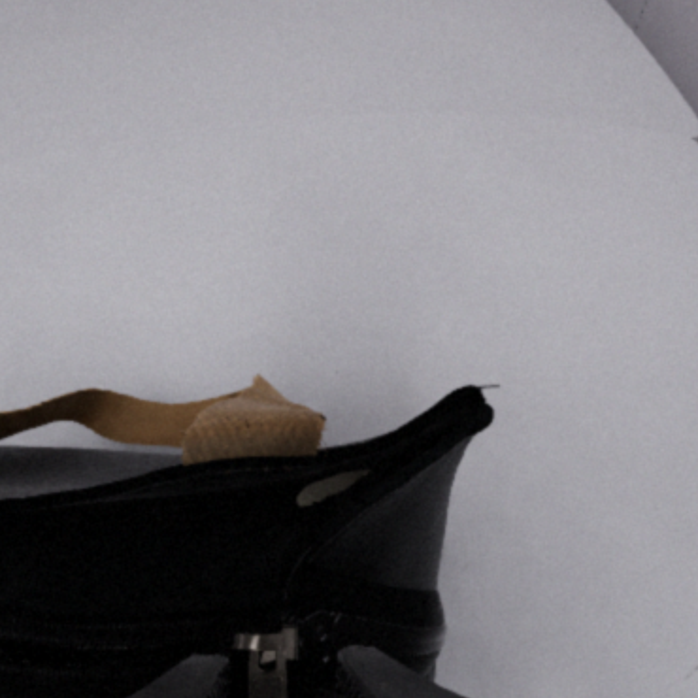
Figure out whether the point at <472, 216> or the point at <308, 653> is nearer the camera. Format: JSON
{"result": "point at <308, 653>"}
Is the point at <10, 51> nearer the camera than the point at <349, 604>, or is it the reverse? Format: JSON
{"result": "point at <349, 604>"}
Which is at less depth: the point at <540, 472> or the point at <597, 182>? Format: JSON
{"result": "point at <540, 472>"}
Along the viewing direction, how far away is the point at <259, 82> in meters? Format: JSON
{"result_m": 0.451}
how far away is the point at <472, 216> from the point at <259, 82>
(in meters) Format: JSON
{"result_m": 0.213}
